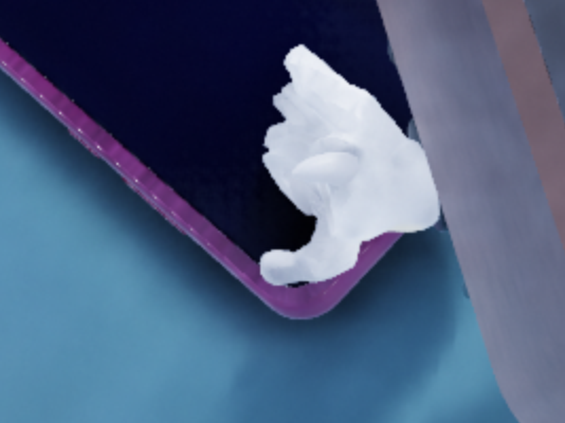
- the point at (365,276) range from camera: 32.6 cm
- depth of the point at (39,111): 36.4 cm
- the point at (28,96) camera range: 36.6 cm
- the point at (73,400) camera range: 33.2 cm
